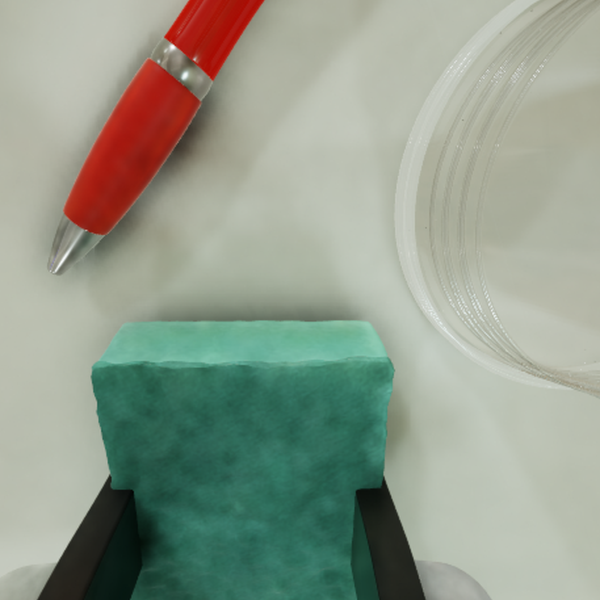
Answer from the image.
Give me the range from the camera to the green sponge at [221, 544]. In centimeters, please. Answer: 8.3 cm
Say the depth of the spot at [264, 223]. In centimeters, please. Answer: 8.8 cm
Could you estimate how far the spot at [138, 223] is from the camera? In centimeters, please. Answer: 8.6 cm
Is it more than 9 cm from the camera to the spot at [209, 353]? Answer: no
I'm wondering how far the green sponge at [221, 544] is from the spot at [206, 246]. In centimeters, please. Answer: 6.9 cm
For this photo, is the spot at [83, 481] or the spot at [206, 246] closer to the camera? Answer: the spot at [206, 246]
